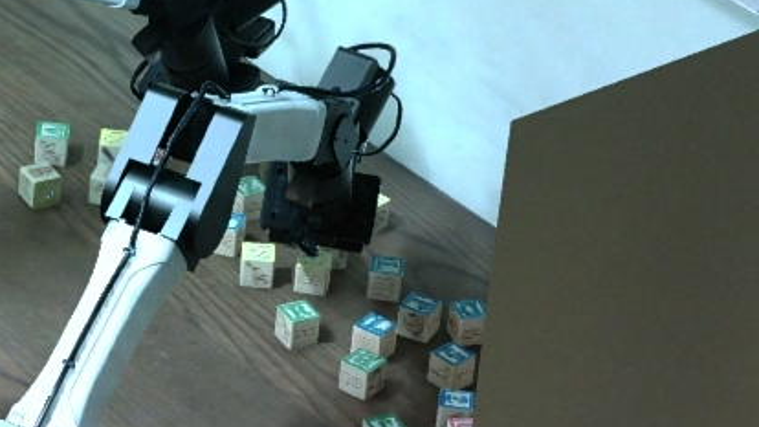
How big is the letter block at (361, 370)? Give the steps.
Physical size ~ 4.3 cm
Opposite edges: (358, 397), (365, 350)
Size in pixels = sqrt((365 - 358)**2 + (397 - 350)**2) = 48 px
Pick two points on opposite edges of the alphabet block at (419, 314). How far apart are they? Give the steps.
Physical size ~ 4.0 cm
Opposite edges: (411, 338), (425, 297)
Size in pixels = sqrt((425 - 411)**2 + (338 - 297)**2) = 43 px
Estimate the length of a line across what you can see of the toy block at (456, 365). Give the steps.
Physical size ~ 4.1 cm
Opposite edges: (429, 362), (474, 368)
Size in pixels = sqrt((474 - 429)**2 + (368 - 362)**2) = 45 px
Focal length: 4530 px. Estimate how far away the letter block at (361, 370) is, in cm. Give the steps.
Depth = focal length * physical size / size in pixels = 4530 * 4.3 / 48 = 405.8 cm
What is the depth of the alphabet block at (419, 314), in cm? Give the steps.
Depth = focal length * physical size / size in pixels = 4530 * 4.0 / 43 = 421.4 cm
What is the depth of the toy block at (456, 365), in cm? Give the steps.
Depth = focal length * physical size / size in pixels = 4530 * 4.1 / 45 = 412.7 cm
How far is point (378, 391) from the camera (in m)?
4.040
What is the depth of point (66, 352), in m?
3.659
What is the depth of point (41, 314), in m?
4.109
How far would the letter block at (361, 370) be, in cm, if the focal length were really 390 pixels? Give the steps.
Depth = focal length * physical size / size in pixels = 390 * 4.3 / 48 = 34.9 cm
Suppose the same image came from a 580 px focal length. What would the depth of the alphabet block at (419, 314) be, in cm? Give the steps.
Depth = focal length * physical size / size in pixels = 580 * 4.0 / 43 = 54.0 cm
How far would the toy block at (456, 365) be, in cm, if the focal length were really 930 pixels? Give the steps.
Depth = focal length * physical size / size in pixels = 930 * 4.1 / 45 = 84.7 cm
